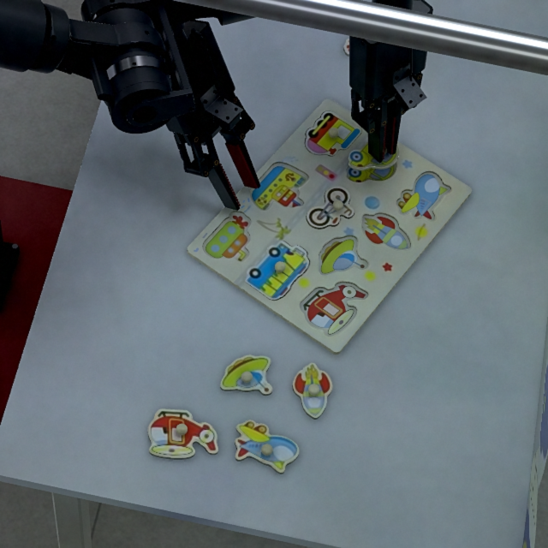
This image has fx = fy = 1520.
| the surface at (181, 305) depth from viewpoint (m) | 1.8 |
| additional distance the surface at (128, 370) beyond the surface at (180, 95) (m) | 0.3 |
| depth of the cream wooden vehicle puzzle board near (382, 217) (m) | 1.9 |
| the surface at (539, 369) depth (m) | 1.8 |
| the surface at (306, 276) depth (m) | 1.8 |
| viewer distance to the surface at (210, 30) (m) | 1.7 |
